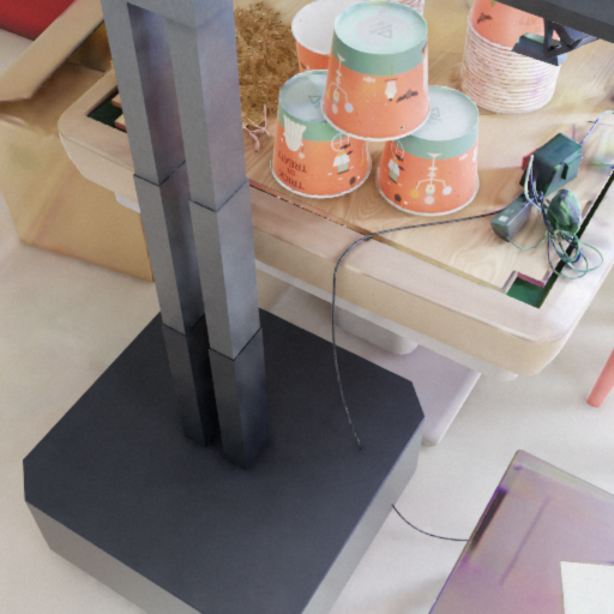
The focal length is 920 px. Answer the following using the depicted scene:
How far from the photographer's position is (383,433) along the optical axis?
177.0cm

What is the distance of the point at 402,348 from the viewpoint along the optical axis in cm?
209.4

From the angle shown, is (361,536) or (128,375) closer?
(361,536)

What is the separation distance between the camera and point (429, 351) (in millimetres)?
2140

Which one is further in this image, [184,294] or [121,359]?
[121,359]

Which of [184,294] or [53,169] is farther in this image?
[53,169]

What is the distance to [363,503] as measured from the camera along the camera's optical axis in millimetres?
1677

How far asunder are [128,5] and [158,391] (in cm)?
95.9

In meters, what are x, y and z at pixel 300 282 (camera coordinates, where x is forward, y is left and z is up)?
(1.578, 0.011, 0.042)

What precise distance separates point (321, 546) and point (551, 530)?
408 mm

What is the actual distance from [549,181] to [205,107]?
0.598m

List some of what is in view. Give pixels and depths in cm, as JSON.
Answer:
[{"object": "orange paper cup", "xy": [385, 89], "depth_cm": 126.7}]

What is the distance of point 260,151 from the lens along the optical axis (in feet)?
4.975

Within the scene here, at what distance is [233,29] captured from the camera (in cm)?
105.5

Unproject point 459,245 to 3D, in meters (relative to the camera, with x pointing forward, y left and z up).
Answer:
(1.381, -0.230, 0.093)

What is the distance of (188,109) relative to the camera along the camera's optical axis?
1089 millimetres

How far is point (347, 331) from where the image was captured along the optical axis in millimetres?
2179

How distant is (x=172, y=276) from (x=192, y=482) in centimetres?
49.6
